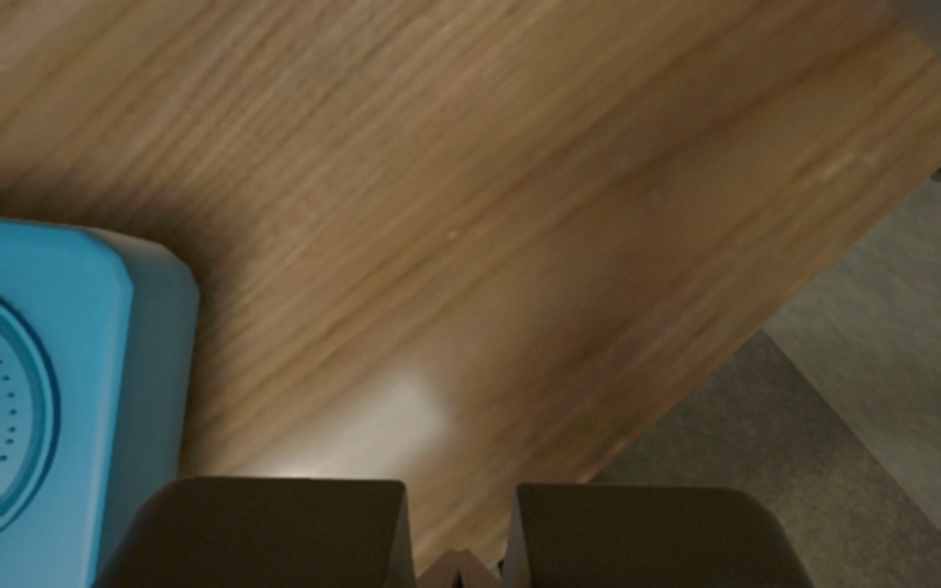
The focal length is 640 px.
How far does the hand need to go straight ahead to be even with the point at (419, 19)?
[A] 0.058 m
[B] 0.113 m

B

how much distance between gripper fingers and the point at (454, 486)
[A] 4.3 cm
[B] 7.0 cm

A

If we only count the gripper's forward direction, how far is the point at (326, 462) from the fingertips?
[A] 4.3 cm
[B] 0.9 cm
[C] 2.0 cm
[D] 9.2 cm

A

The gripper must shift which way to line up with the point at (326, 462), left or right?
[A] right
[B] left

B

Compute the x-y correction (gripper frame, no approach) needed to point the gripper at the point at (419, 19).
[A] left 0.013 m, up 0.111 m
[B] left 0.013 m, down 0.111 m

A

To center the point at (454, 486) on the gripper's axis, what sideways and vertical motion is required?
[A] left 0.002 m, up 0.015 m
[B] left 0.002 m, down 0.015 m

B

